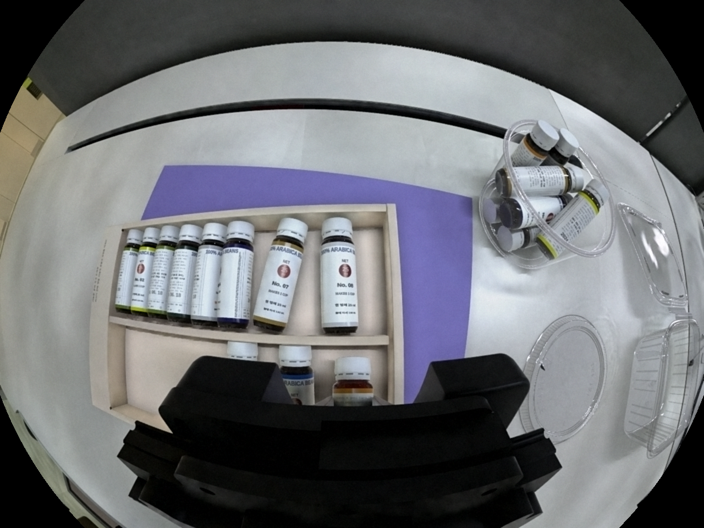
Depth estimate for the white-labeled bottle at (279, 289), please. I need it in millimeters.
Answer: 163mm.
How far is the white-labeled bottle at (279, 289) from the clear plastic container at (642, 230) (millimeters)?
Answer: 440mm.
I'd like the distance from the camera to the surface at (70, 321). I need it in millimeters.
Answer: 180mm.
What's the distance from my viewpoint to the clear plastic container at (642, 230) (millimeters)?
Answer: 185mm.
